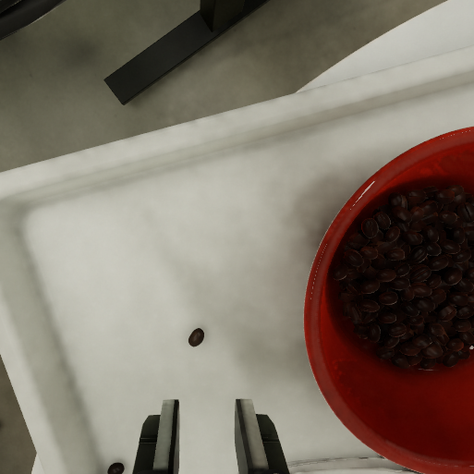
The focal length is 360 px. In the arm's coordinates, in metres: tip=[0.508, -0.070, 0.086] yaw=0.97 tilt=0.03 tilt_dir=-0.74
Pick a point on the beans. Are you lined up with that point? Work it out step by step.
Beans: pixel (465, 313)
Spot straight below the gripper: (204, 339)
Error right in the picture ≈ 0.141 m
Error up in the picture ≈ 0.026 m
Picture right, in the arm's axes = (cos(yaw), sin(yaw)) = (cos(0.97), sin(0.97)) = (0.565, 0.825)
Picture up, in the arm's axes = (-sin(yaw), cos(yaw)) = (-0.825, 0.565)
Move = error right × picture right + error up × picture up = 0.141 × (0.565, 0.825) + 0.026 × (-0.825, 0.565) = (0.058, 0.131) m
Goal = tip + move = (0.508, -0.070) + (0.058, 0.131) = (0.566, 0.061) m
Length of the move = √(0.058² + 0.131²) = 0.143 m
Lined up (within 0.02 m)? 0.143 ≥ 0.02, so no
